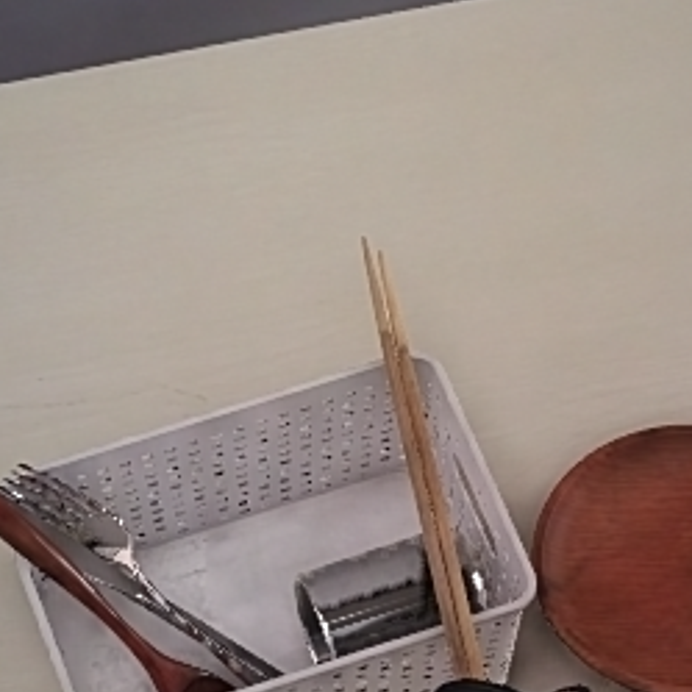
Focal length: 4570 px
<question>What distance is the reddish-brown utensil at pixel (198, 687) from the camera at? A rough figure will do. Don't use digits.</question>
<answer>Two hundred ten centimetres.</answer>
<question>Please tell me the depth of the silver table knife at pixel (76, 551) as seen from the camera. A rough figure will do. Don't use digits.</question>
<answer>Two hundred eight centimetres.</answer>
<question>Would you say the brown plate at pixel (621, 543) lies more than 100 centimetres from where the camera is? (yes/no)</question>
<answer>Yes.</answer>
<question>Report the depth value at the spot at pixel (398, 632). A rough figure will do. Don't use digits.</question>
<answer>Two hundred seven centimetres.</answer>
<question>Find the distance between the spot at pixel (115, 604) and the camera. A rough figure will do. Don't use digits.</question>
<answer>Two hundred fifteen centimetres.</answer>
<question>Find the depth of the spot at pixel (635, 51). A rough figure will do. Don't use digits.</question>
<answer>Two hundred thirty-two centimetres.</answer>
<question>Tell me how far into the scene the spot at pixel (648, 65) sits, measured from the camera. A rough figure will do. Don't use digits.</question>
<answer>Two hundred thirty-two centimetres.</answer>
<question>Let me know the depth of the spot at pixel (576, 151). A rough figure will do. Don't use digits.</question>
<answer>Two hundred twenty-nine centimetres.</answer>
